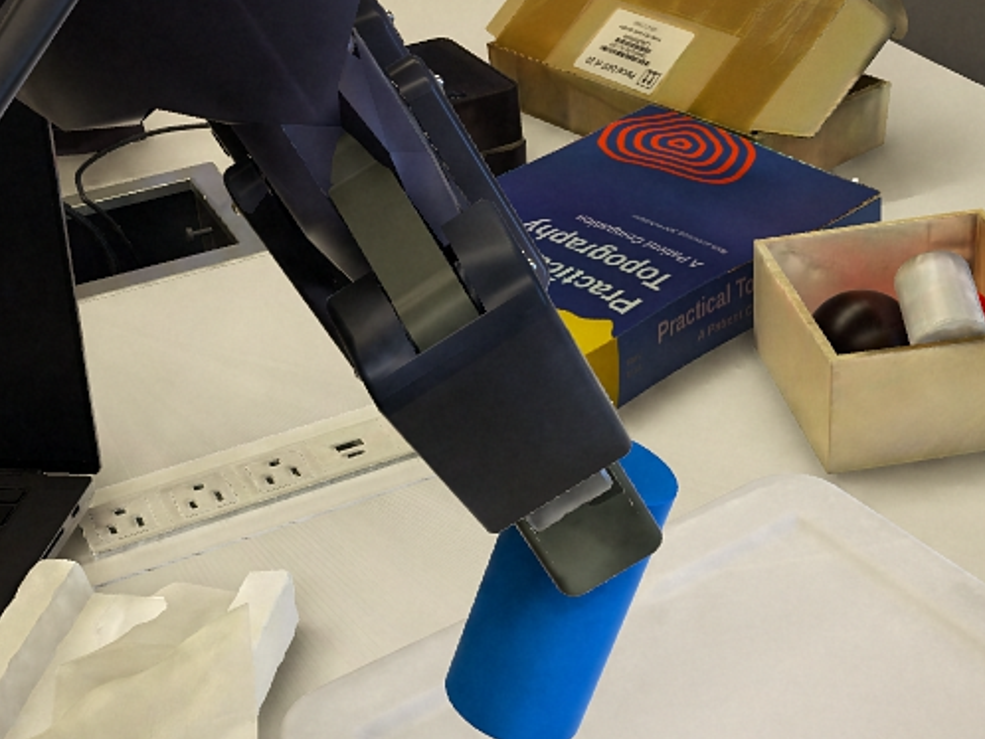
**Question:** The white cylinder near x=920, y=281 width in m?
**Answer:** 0.034 m

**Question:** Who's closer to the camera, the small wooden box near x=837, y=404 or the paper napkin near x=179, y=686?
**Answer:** the paper napkin

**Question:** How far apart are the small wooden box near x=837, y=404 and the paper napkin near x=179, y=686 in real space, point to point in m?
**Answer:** 0.316 m

